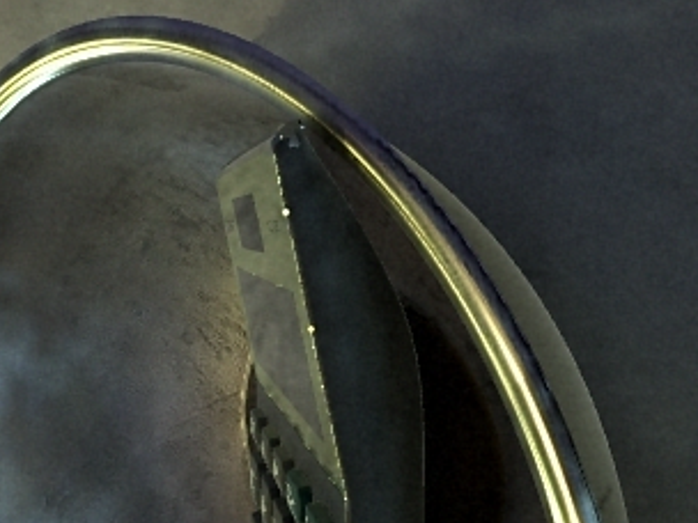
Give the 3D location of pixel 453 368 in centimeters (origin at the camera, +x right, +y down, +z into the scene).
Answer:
(2.3, 2.4, 20.8)

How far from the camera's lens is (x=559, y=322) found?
192mm

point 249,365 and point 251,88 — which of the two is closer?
point 251,88

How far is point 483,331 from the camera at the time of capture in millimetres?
114

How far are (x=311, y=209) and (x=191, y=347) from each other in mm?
142

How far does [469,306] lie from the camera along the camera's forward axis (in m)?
0.115

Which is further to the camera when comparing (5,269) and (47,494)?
(47,494)

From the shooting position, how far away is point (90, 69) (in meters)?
0.169

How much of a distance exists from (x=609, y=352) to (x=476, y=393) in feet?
0.107

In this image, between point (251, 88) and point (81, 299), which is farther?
point (81, 299)

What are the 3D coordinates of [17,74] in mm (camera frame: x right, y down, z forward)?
(-69, -39, 177)

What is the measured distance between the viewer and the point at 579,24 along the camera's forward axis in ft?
0.593

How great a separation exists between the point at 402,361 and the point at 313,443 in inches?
0.90

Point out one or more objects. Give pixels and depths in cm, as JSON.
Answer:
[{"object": "grey calculator", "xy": [350, 368], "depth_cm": 12.3}]

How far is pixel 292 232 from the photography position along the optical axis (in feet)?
0.399

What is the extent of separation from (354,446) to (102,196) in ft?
0.418

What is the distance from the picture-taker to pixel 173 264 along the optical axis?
0.798 feet

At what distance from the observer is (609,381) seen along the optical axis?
187mm
